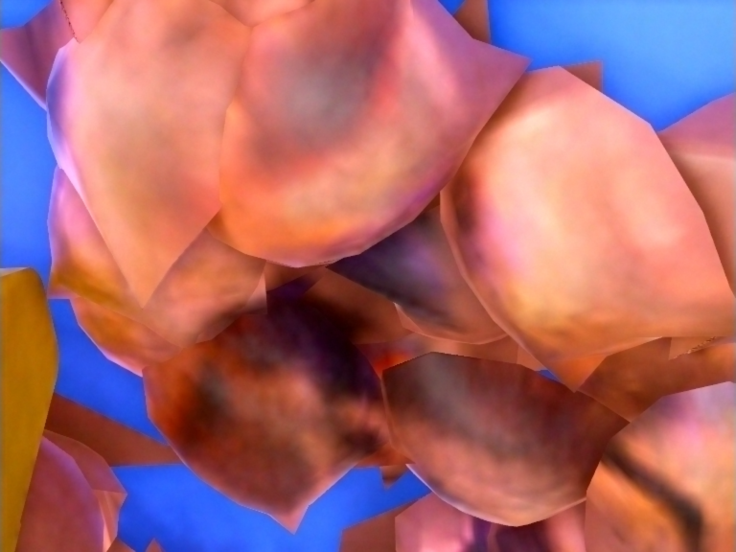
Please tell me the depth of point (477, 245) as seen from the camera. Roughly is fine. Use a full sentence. Along the camera's viewing axis, point (477, 245) is 8 cm out.
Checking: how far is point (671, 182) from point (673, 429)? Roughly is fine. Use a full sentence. Between point (671, 182) and point (673, 429), the distance is 3 cm.
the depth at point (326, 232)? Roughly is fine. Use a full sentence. In this image, the depth of point (326, 232) is roughly 7 cm.
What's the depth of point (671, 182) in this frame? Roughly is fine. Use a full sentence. The camera sees point (671, 182) at a depth of 8 cm.
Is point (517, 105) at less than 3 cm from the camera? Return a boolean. false
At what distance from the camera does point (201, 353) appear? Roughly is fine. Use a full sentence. Point (201, 353) lies at roughly 9 cm from the camera.
